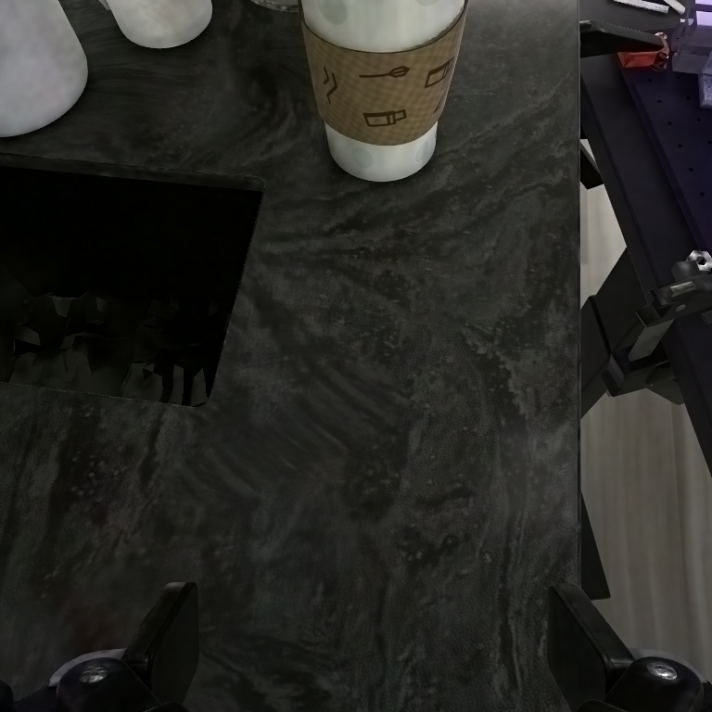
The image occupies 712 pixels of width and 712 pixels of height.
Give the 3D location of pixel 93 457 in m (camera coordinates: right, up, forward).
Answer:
(-0.125, -0.048, 0.297)

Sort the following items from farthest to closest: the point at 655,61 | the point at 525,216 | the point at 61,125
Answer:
the point at 655,61 > the point at 61,125 > the point at 525,216

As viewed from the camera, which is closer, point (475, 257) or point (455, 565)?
point (455, 565)

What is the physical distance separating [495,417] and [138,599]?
0.180m

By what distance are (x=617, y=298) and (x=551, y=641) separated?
2.111ft

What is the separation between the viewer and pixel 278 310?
32.8 centimetres

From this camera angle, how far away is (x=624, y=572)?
1076mm

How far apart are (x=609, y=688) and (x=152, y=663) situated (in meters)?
0.086

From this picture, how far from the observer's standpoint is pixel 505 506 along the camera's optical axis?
0.925 feet

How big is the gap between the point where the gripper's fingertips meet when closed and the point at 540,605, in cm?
12.8

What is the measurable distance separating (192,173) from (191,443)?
0.553ft

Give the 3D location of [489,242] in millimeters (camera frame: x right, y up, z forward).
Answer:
(73, 62, 342)

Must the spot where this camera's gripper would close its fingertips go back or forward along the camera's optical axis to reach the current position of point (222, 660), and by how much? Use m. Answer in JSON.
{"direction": "forward", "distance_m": 0.091}

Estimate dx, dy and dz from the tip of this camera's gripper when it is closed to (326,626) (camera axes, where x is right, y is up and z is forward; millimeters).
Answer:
(-16, -49, 95)

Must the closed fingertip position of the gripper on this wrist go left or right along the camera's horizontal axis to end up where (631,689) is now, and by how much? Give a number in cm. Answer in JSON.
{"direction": "right", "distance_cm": 4.2}

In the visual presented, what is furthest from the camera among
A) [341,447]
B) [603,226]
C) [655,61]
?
[603,226]

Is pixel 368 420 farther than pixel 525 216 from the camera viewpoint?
No

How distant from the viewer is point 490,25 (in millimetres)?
416

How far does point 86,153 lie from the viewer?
0.378m

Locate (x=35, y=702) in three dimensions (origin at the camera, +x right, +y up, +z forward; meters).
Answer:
(-0.056, -0.061, 0.109)

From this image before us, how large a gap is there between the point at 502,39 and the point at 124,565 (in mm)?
384

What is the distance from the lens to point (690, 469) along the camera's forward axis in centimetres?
114.8

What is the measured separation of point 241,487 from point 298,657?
0.252ft

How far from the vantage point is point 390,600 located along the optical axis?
0.875 feet

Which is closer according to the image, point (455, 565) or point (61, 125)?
point (455, 565)

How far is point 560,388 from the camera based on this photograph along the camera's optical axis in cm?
30.5

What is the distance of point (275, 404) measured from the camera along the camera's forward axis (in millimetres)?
306
